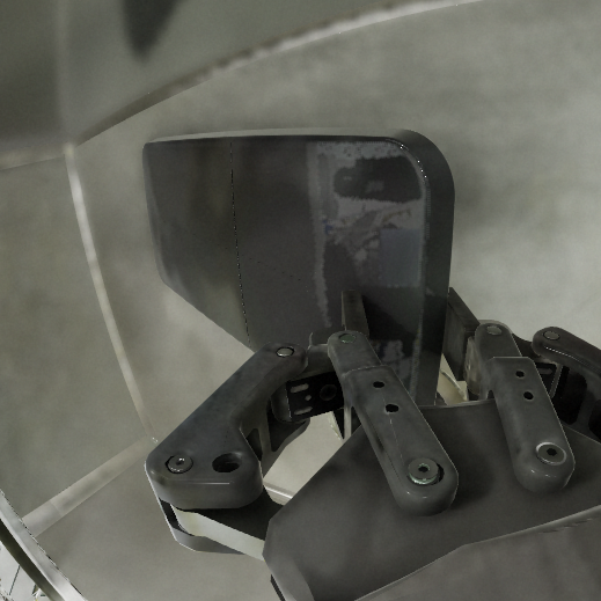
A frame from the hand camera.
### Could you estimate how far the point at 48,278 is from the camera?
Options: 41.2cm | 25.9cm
41.2cm

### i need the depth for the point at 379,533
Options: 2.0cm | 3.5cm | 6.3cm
6.3cm

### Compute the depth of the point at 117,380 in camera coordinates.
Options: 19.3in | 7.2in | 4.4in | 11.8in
19.3in

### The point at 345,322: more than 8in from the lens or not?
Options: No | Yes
No

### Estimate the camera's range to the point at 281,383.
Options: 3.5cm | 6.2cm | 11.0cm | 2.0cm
11.0cm

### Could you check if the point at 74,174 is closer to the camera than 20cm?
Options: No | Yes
No

